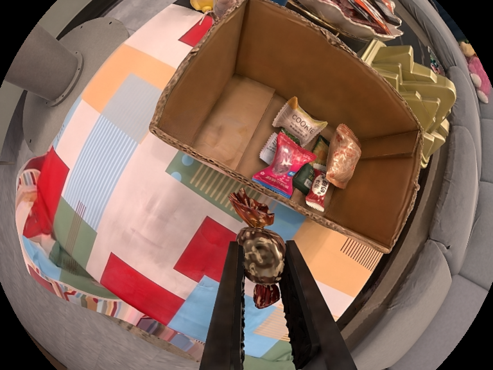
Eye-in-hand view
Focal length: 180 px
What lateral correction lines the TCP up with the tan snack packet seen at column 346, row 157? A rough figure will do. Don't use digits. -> Five inches right.
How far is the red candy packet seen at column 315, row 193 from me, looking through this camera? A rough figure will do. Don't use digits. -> Nine inches.
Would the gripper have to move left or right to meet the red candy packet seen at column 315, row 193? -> Right.
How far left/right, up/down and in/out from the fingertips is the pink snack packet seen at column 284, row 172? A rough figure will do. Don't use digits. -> Two inches right, then one inch up, then six inches forward.
